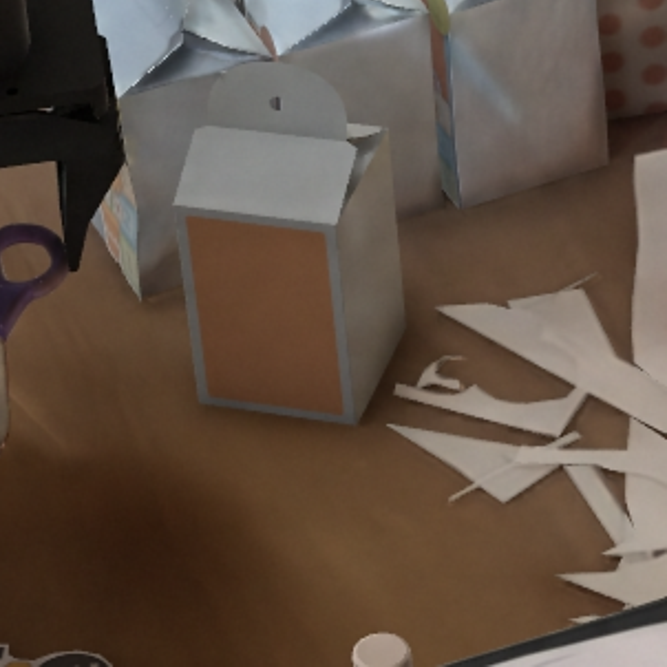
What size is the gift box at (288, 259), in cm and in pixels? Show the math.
True size: about 13.6 cm
Opposite edges: (270, 61), (303, 417)
Size in the image = sqrt((303 - 270)^2 + (417 - 61)^2) = 358 px
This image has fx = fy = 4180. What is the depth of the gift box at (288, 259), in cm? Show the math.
Distance = focal length * true size / size in the image = 4180 * 13.6 / 358 = 158.8 cm
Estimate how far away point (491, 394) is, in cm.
154.5
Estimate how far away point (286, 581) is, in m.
1.473
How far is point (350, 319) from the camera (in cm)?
151.7
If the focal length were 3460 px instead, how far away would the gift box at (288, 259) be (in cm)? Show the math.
Distance = focal length * true size / size in the image = 3460 * 13.6 / 358 = 131.4 cm
